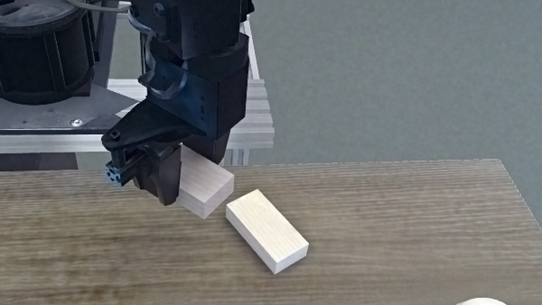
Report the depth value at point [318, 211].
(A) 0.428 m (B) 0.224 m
A
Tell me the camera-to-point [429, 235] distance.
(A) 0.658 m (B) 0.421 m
B
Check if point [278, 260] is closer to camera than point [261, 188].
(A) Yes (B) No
A
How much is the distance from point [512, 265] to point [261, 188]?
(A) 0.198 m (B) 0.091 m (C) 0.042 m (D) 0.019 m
A
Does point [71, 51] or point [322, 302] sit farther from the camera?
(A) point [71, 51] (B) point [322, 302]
A
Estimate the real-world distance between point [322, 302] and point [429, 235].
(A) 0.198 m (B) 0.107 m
B
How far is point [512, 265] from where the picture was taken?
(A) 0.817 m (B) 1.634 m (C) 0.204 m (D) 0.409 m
D
